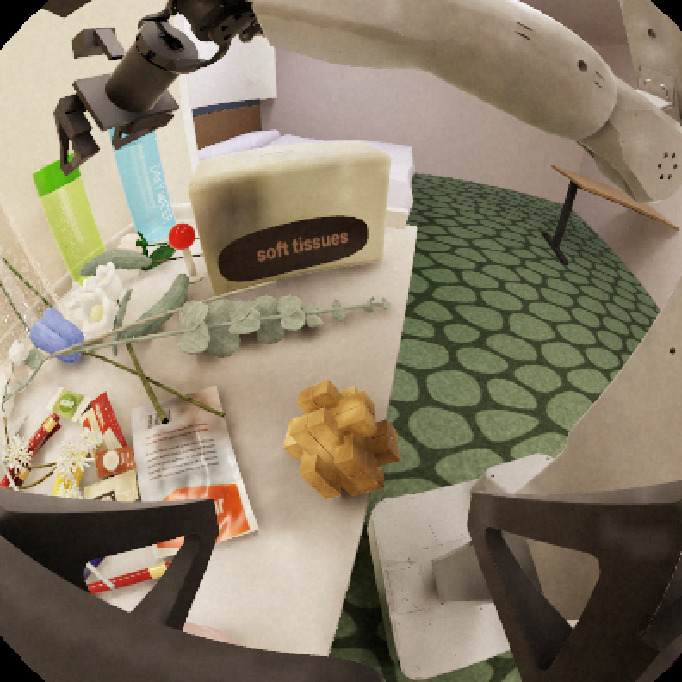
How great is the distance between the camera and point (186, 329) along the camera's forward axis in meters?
0.233

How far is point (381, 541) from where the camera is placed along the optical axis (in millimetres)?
659

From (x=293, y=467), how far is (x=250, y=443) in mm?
34

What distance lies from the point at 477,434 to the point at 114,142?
1.339 m

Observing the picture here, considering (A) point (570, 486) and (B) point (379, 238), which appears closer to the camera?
(A) point (570, 486)

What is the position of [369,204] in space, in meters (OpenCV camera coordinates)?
(0.027, -0.135, 0.288)

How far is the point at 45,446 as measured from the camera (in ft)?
0.561

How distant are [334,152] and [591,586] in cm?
44.6

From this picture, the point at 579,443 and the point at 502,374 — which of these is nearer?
the point at 579,443

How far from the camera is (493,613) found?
48.5cm

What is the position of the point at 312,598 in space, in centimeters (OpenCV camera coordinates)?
(-1.6, 13.1, 12.2)

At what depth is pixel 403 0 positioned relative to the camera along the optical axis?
10.6cm

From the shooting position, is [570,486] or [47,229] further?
[47,229]

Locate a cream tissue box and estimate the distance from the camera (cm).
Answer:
[324, 205], 27.7 cm

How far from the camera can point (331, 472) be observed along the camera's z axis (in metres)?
0.149

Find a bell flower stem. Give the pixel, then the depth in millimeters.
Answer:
[21, 379], 199 millimeters

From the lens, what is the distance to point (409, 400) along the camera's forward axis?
4.142ft

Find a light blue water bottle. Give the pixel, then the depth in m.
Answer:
(148, 202), 0.373 m

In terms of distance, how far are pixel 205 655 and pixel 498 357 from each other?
5.307 feet

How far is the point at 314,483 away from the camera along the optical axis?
14.4 centimetres

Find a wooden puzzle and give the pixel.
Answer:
(341,440)
